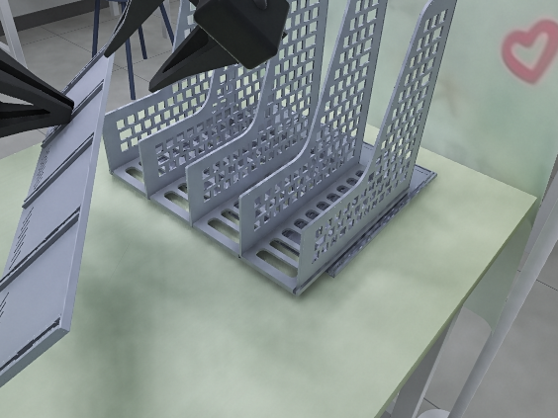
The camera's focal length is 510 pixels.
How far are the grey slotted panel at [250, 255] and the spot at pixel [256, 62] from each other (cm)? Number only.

34.1

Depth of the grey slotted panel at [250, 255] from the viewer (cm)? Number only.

57.7

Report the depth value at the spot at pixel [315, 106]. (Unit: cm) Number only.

71.7

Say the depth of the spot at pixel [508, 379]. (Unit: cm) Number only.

132.7

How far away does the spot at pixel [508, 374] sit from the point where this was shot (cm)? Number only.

134.0

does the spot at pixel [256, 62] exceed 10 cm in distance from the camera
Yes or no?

Yes

